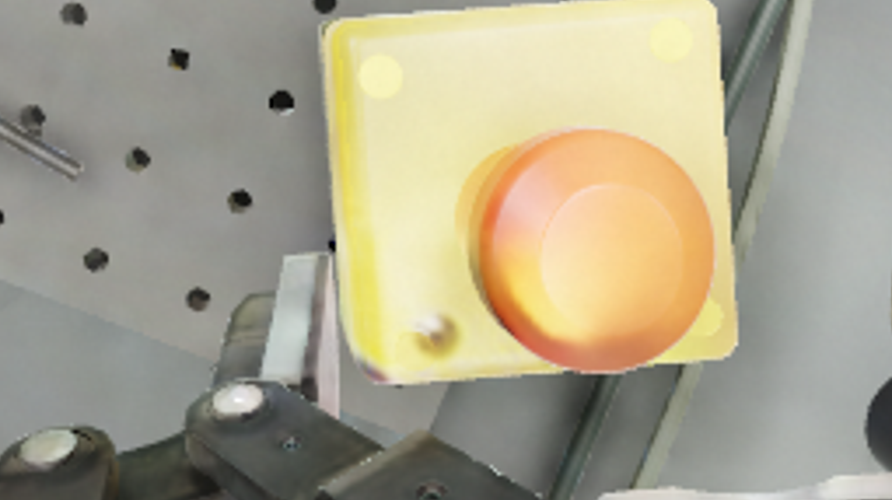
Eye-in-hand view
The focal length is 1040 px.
Prompt: check: width of the stop button at pixel (575, 134) < 7 in?
Response: yep

